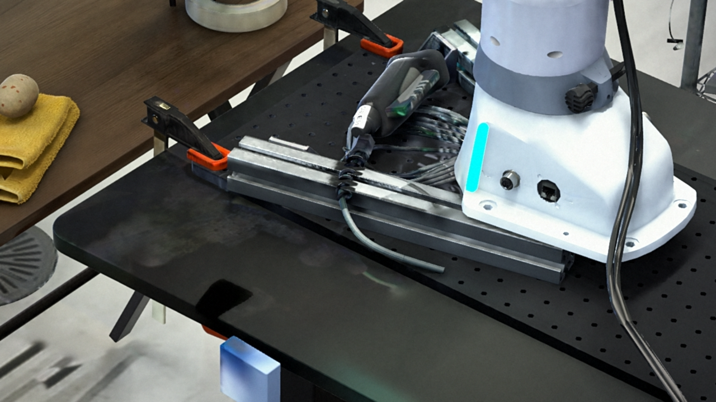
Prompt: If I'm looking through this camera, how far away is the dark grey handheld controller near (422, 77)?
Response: Approximately 227 cm

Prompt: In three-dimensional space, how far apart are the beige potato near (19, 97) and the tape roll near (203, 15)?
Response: Approximately 29 cm

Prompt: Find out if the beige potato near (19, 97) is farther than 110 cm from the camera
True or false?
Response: True

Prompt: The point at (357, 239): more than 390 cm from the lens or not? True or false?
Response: False

